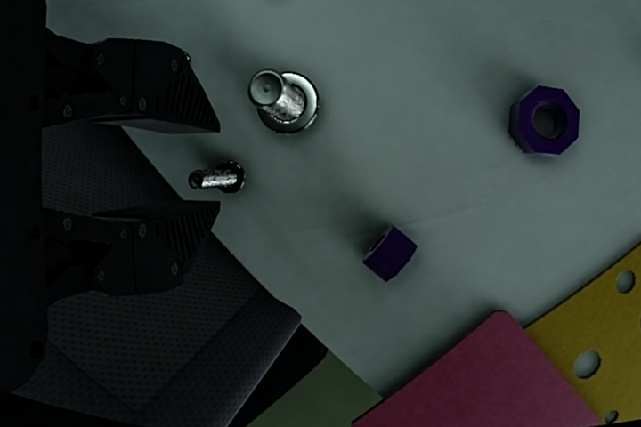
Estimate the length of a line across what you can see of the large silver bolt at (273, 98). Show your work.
Physical span ≈ 1.9 cm
Opposite edges: (263, 110), (289, 81)
Apparent span = √((289 - 263)² + (110 - 81)²) = 39 px
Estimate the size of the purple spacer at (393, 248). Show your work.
Physical span ≈ 2.8 cm
Opposite edges: (374, 273), (405, 234)
Apparent span = √((405 - 374)² + (273 - 234)²) = 50 px
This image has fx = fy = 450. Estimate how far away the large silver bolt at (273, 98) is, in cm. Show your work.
Distance = focal length × physical span / apparent span = 450 × 1.9 / 39 = 21.9 cm
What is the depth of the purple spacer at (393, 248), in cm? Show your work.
Distance = focal length × physical span / apparent span = 450 × 2.8 / 50 = 25.2 cm
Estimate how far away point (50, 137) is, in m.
0.262
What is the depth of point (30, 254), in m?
0.069
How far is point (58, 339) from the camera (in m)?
0.164
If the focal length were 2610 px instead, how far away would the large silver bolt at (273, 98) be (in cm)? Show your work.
Distance = focal length × physical span / apparent span = 2610 × 1.9 / 39 = 127.2 cm
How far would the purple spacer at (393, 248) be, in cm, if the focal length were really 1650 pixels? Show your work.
Distance = focal length × physical span / apparent span = 1650 × 2.8 / 50 = 92.4 cm
